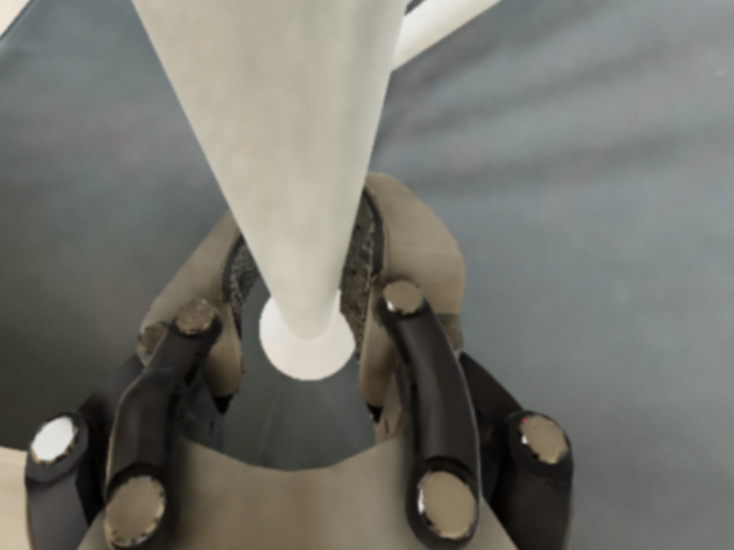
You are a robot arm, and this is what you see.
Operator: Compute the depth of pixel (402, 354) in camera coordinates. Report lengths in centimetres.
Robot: 8 centimetres
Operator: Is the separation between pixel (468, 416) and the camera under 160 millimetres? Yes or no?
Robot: yes
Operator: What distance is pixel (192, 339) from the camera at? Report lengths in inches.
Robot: 3 inches
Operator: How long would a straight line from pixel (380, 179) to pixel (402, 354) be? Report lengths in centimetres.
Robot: 4 centimetres
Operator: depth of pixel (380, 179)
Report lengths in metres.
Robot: 0.10 metres
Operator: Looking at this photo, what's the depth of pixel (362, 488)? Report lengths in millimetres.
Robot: 67 millimetres
